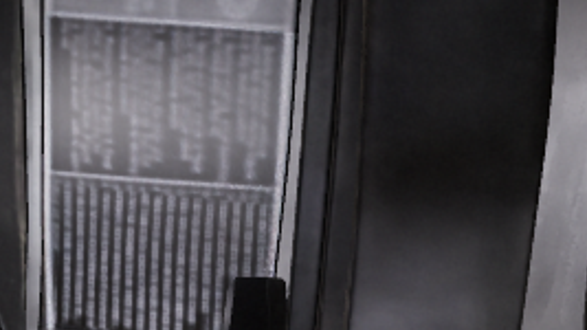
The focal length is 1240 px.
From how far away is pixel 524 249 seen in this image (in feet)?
0.620

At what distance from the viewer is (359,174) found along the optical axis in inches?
7.36

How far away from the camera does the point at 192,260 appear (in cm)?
24.4

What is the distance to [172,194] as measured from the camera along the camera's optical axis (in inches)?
9.43

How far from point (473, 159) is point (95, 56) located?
0.081 m

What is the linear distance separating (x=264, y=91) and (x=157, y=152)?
0.079ft

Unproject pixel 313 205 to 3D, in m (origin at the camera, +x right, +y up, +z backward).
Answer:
(0.004, -0.008, -0.236)

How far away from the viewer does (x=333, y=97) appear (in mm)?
229

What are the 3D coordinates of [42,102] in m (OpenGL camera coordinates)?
(-0.048, 0.012, -0.235)

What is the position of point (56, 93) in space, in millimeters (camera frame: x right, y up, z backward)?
(-45, 14, -234)

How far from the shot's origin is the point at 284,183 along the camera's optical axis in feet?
0.780

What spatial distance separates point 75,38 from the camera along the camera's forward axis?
230 mm

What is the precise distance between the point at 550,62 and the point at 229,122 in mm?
70

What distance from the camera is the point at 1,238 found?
24.4cm

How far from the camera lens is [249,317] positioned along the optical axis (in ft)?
0.498
